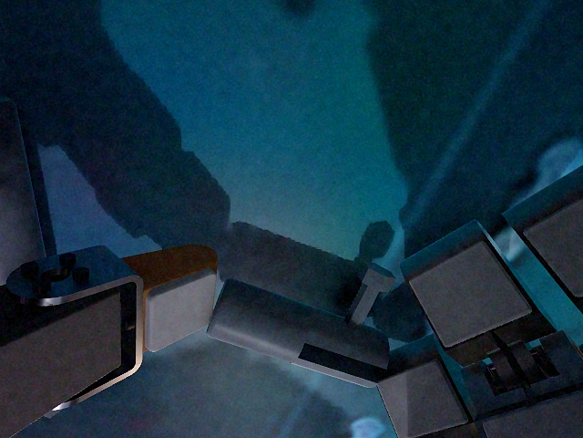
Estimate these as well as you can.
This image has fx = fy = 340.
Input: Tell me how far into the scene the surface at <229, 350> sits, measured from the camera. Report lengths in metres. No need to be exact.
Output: Roughly 0.16 metres.
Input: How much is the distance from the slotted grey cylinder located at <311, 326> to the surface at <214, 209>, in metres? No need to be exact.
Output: About 0.06 metres.
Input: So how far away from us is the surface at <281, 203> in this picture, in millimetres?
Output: It's roughly 127 millimetres from the lens.
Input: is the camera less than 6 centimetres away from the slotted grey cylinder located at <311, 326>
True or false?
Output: False
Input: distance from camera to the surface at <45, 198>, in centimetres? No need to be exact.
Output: It's 13 centimetres away.
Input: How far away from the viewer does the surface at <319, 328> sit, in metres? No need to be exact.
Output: Close to 0.12 metres.
